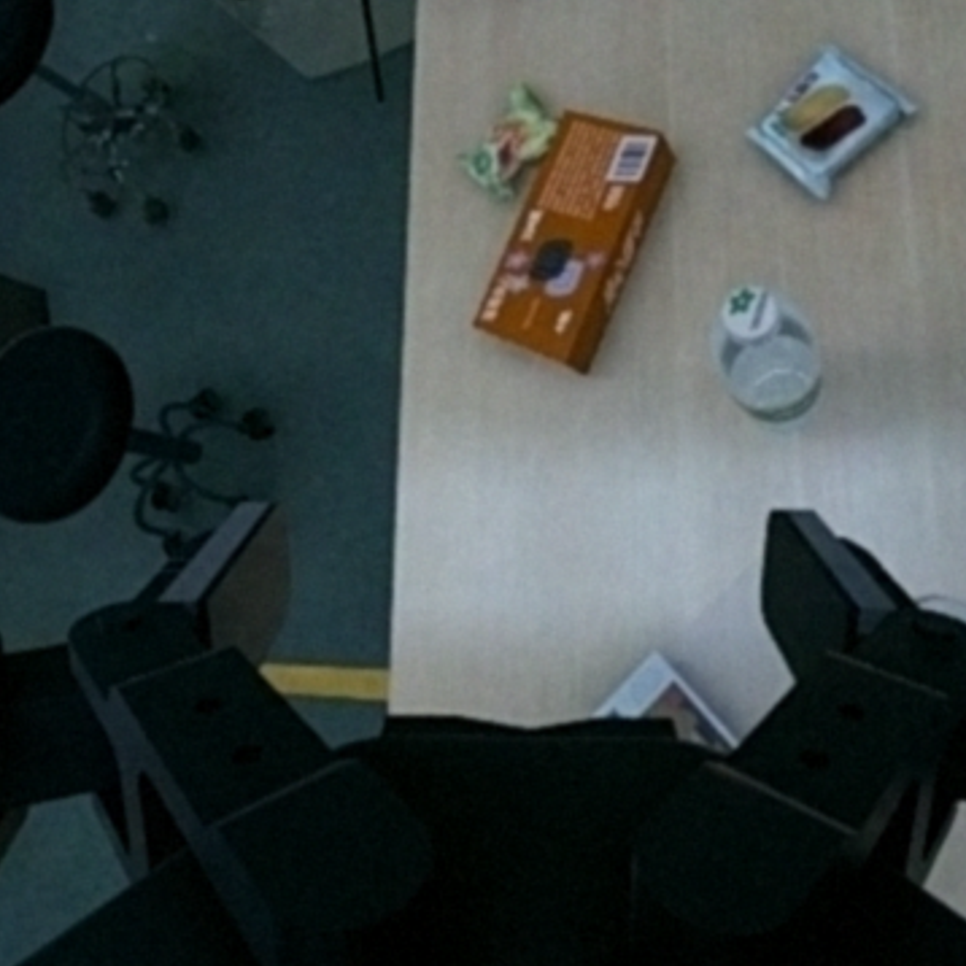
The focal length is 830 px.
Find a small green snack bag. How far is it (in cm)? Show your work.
Pixel: (500, 160)
Endpoints: (480, 182), (542, 106)
Size in the image = sqrt((542 - 480)^2 + (182 - 106)^2) = 98 px
Actual size: about 9.2 cm
Distance = focal length * actual size / size in the image = 830 * 9.2 / 98 = 77.9 cm
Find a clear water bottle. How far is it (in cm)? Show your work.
Pixel: (778, 406)
Endpoints: (723, 381), (819, 349)
Size in the image = sqrt((819 - 723)^2 + (381 - 349)^2) = 101 px
Actual size: about 6.0 cm
Distance = focal length * actual size / size in the image = 830 * 6.0 / 101 = 49.3 cm
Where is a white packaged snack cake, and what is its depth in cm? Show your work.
Pixel: (848, 120)
Endpoints: (788, 169), (871, 75)
Size in the image = sqrt((871 - 788)^2 + (169 - 75)^2) = 125 px
Actual size: about 9.4 cm
Distance = focal length * actual size / size in the image = 830 * 9.4 / 125 = 62.4 cm
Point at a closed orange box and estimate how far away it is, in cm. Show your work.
Pixel: (605, 217)
Endpoints: (528, 353), (623, 124)
Size in the image = sqrt((623 - 528)^2 + (353 - 124)^2) = 248 px
Actual size: about 21.0 cm
Distance = focal length * actual size / size in the image = 830 * 21.0 / 248 = 70.3 cm
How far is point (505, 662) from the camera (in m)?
0.696
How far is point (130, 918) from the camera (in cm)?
6.4
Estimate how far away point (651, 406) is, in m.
0.696
